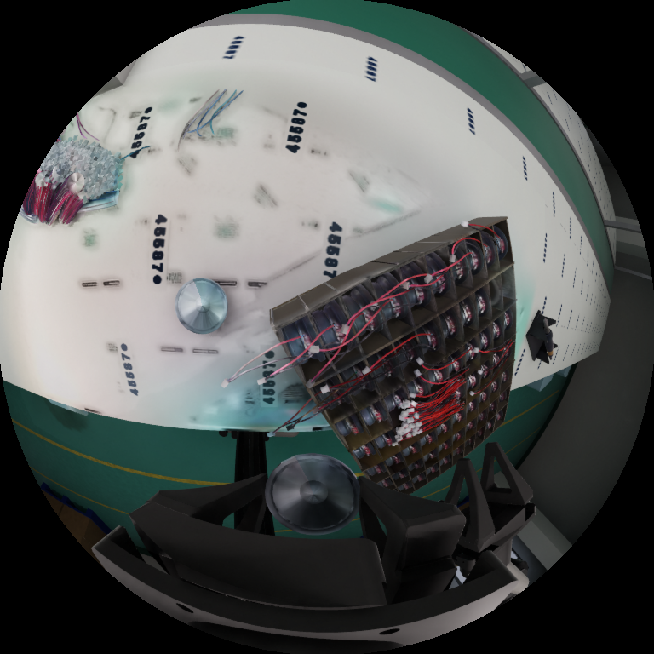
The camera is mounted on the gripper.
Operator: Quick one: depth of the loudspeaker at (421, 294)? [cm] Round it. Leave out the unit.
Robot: 21
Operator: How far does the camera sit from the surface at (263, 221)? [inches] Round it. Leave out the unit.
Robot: 8
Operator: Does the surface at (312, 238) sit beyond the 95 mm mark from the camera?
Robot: Yes.
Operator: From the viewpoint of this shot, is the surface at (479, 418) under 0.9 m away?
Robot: Yes.
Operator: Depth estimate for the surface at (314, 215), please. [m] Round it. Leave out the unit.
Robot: 0.22
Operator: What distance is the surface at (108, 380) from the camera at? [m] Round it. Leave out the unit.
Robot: 0.20
